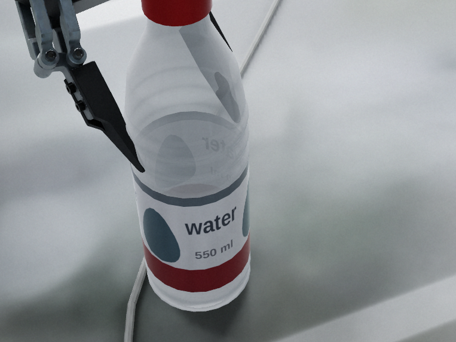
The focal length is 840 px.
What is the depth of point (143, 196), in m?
0.435
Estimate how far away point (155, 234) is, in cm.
45.0
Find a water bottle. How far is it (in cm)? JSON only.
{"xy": [188, 253], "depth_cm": 44.9}
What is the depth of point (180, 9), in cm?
35.9
